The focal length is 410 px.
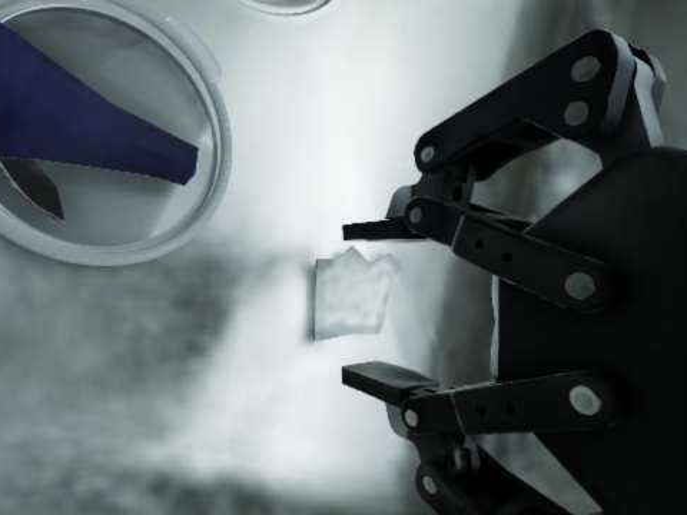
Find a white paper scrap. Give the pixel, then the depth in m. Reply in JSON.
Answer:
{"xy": [362, 285], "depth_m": 0.208}

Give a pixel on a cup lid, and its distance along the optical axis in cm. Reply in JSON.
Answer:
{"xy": [146, 168], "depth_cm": 13.8}

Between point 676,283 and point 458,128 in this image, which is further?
point 458,128

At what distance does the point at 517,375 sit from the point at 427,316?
0.430 ft

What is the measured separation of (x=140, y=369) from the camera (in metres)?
0.145

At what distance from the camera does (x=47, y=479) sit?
0.384 feet

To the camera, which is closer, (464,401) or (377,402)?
(464,401)

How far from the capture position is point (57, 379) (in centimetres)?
12.8

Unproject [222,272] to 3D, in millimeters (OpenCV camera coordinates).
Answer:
(-50, 6, 166)

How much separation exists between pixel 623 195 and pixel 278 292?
129mm

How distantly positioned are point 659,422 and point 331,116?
166 mm

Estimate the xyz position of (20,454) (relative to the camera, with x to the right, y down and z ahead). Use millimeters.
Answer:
(-97, 59, 116)

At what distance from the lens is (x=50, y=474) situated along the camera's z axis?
0.118 meters

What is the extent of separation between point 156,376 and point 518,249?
0.424ft

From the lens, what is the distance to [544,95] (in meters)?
0.106

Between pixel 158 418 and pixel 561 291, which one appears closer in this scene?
pixel 561 291

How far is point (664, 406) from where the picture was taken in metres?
0.089

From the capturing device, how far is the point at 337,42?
20.3 cm

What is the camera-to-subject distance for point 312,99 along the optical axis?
19.4cm
